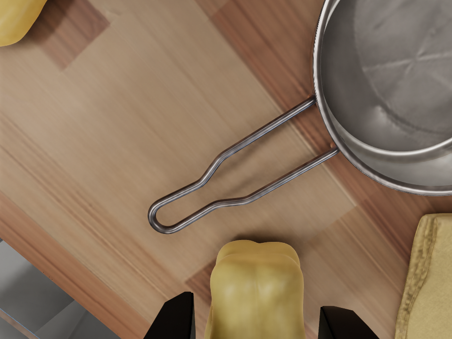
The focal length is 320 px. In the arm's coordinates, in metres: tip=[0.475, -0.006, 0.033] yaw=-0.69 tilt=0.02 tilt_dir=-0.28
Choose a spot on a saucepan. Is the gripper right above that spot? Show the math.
Saucepan: pixel (410, 140)
Where the gripper would land: (254, 282)
Offset right in the image ~ 0.069 m
Offset up in the image ~ 0.071 m
Image right, in the arm's axes = (cos(yaw), sin(yaw)) = (cos(-0.69), sin(-0.69)) = (0.771, -0.637)
Image up, in the arm's axes = (-sin(yaw), cos(yaw)) = (0.637, 0.771)
Move = offset right * image right + offset up * image up = 0.069 * (0.771, -0.637) + 0.071 * (0.637, 0.771) = (0.098, 0.011) m
Target = tip + move = (0.475, -0.006) + (0.098, 0.011) = (0.573, 0.005) m
Distance to move = sqrt(0.098**2 + 0.011**2) = 0.099 m
Lined up (within 0.02 m)? 0.099 >= 0.02, so no
